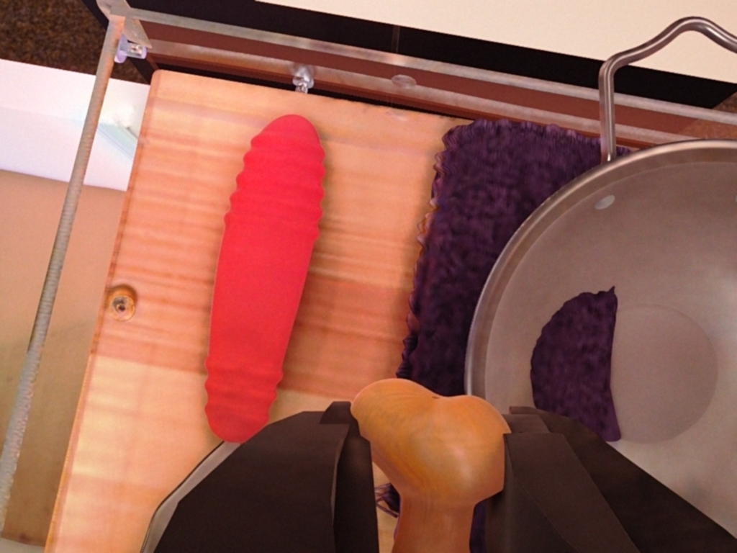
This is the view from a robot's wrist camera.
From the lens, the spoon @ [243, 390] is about fifteen centimetres away.
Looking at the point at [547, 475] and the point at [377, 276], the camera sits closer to the point at [547, 475].
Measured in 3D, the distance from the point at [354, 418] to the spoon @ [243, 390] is seven centimetres.
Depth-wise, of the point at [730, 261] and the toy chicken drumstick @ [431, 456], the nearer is the toy chicken drumstick @ [431, 456].
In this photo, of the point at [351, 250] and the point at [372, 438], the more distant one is the point at [351, 250].
